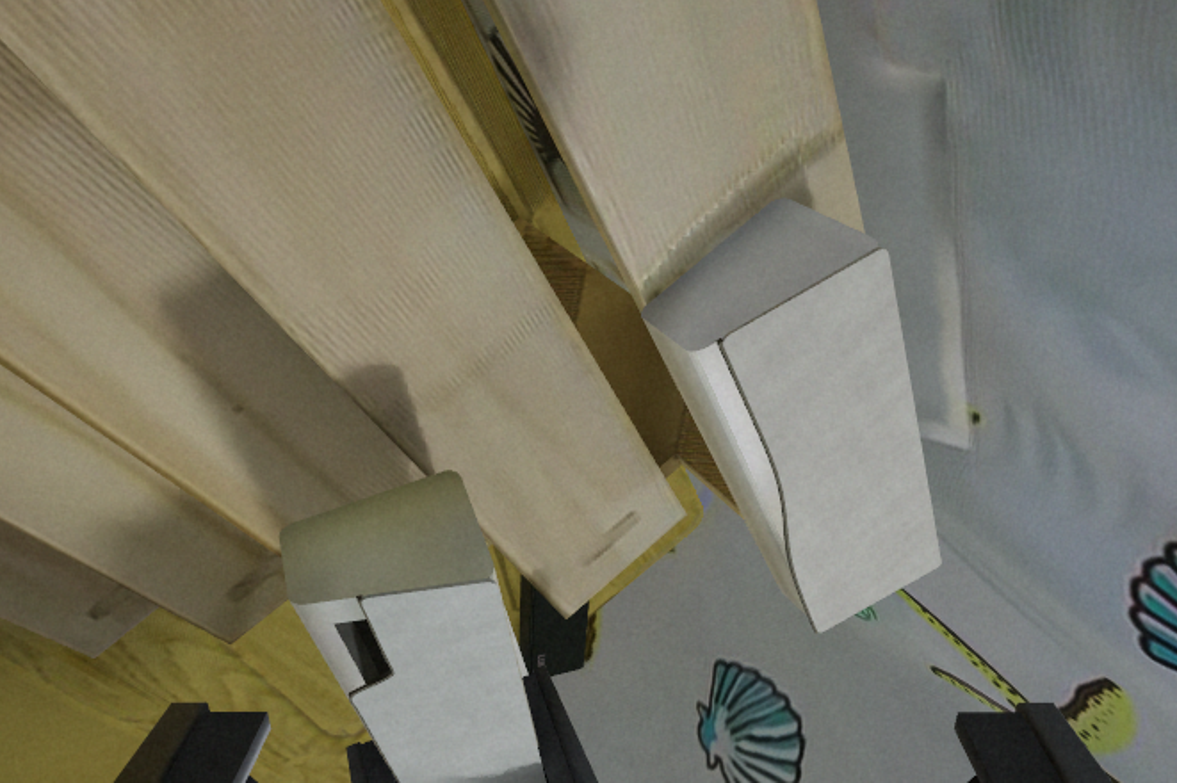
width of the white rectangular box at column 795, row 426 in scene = 0.06 m.
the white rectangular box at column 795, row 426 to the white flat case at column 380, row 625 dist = 0.12 m.
